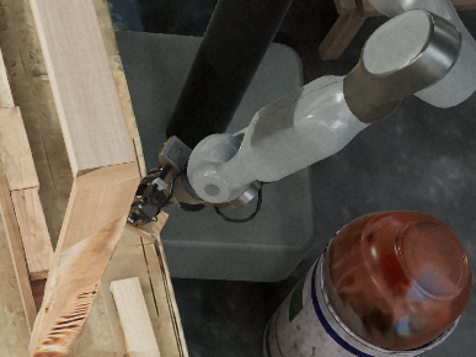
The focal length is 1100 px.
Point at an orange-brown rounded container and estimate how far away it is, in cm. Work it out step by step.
Position in the image: (395, 262)
Endpoints: (333, 310), (462, 245)
Size in the image = sqrt((462 - 333)**2 + (310 - 245)**2) = 144 px
True size ~ 28.0 cm
Depth = focal length * true size / size in the image = 1100 * 28.0 / 144 = 213.9 cm
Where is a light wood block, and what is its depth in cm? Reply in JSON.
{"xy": [140, 344], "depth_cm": 180.7}
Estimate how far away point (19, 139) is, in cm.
189.2
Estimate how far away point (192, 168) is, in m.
1.565
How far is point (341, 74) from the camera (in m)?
3.043
